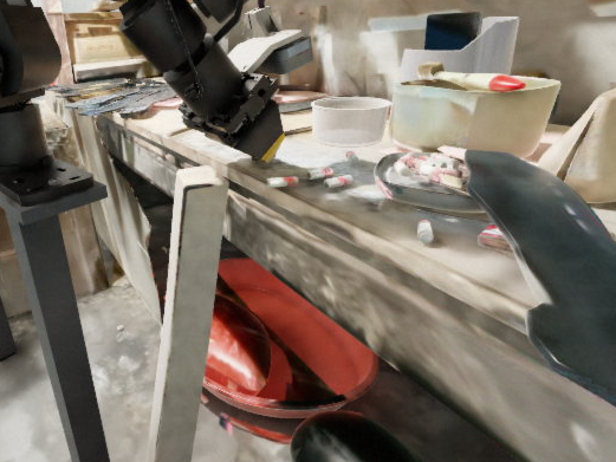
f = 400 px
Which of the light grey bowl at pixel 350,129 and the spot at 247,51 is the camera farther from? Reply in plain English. The light grey bowl at pixel 350,129 sits farther back.
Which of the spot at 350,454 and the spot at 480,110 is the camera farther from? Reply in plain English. The spot at 350,454 sits farther back.
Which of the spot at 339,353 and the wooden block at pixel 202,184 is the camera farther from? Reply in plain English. The spot at 339,353 sits farther back.
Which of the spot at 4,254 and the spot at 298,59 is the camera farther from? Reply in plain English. The spot at 4,254 sits farther back.
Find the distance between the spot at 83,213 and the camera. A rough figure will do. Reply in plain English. 93 cm.
